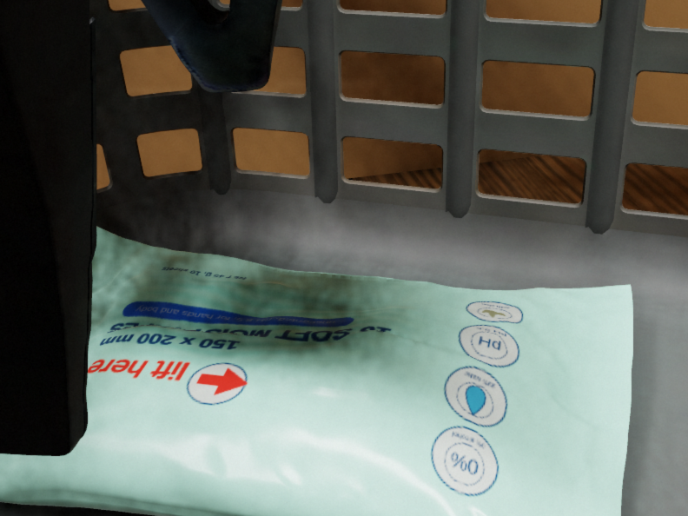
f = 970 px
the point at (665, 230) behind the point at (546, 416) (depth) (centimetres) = 5.7
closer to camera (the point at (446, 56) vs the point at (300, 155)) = point at (446, 56)
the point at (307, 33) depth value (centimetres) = 24.4
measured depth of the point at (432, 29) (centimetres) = 23.3
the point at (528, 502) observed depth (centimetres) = 16.6
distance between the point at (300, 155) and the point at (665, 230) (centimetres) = 15.3
